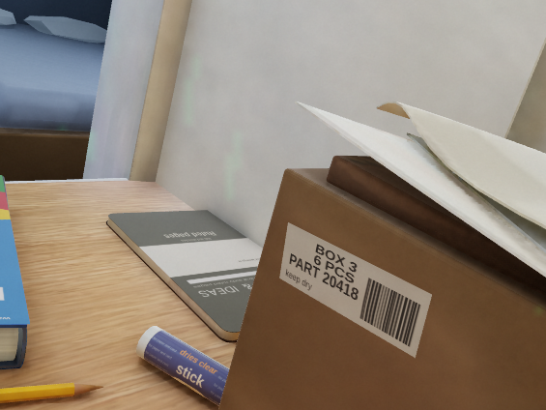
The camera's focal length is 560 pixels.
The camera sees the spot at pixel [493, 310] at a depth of 182 millimeters.
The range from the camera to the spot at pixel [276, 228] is 251 millimeters.
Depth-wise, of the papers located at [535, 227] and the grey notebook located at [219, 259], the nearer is the papers.
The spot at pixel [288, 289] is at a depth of 247 millimeters.
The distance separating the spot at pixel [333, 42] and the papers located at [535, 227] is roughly 329 millimeters.
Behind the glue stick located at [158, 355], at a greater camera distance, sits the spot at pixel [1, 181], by 142 millimeters.
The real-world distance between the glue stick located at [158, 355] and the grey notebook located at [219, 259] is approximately 172 millimeters.
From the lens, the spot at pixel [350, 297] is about 223 millimeters away.
